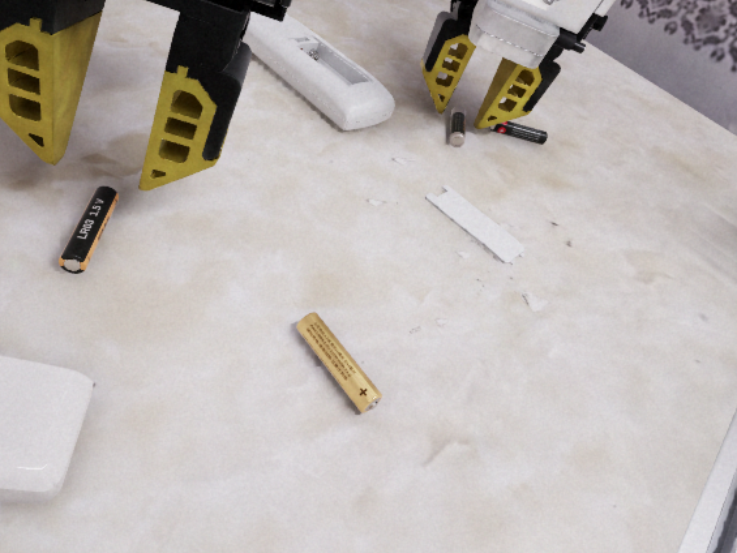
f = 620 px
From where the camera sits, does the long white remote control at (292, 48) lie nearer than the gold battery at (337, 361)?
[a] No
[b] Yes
[a] No

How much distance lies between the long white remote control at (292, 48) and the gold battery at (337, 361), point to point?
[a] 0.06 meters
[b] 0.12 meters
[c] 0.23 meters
[c] 0.23 meters

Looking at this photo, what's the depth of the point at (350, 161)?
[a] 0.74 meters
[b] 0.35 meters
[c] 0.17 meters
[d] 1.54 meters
[b] 0.35 meters

